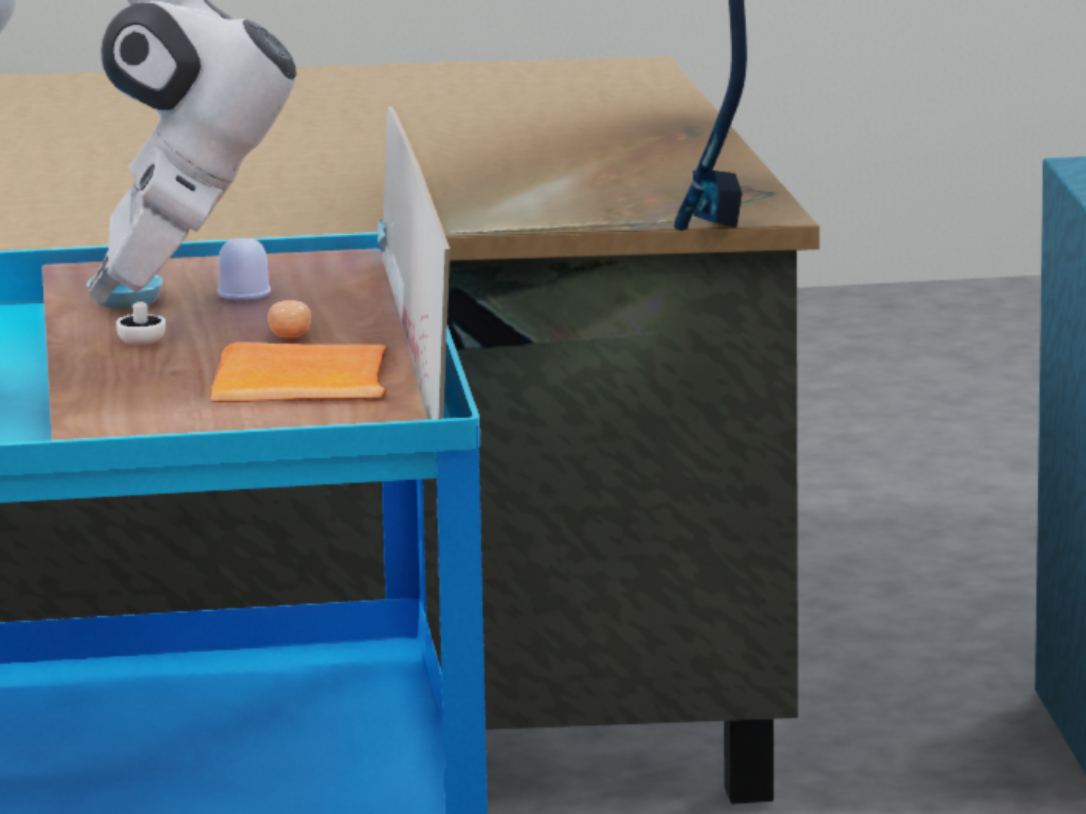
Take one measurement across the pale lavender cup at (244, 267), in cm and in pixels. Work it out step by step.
Actual span: about 6.0 cm
Endpoints: (244, 238), (244, 299)
Apparent span = 299 - 238 = 61 px
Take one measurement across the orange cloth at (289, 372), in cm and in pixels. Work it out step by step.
Actual span: about 14.7 cm
Endpoints: (216, 372), (379, 372)
Apparent span = 379 - 216 = 163 px
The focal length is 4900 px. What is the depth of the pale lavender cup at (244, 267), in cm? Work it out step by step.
Depth = focal length * actual span / apparent span = 4900 * 6.0 / 61 = 482.0 cm
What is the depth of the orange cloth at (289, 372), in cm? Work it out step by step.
Depth = focal length * actual span / apparent span = 4900 * 14.7 / 163 = 441.9 cm
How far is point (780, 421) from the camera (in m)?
5.397
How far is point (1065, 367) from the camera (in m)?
5.639
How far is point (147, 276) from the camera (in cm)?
453.2
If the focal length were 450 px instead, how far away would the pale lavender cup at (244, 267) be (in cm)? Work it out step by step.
Depth = focal length * actual span / apparent span = 450 * 6.0 / 61 = 44.3 cm
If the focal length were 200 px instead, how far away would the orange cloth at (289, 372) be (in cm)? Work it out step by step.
Depth = focal length * actual span / apparent span = 200 * 14.7 / 163 = 18.0 cm
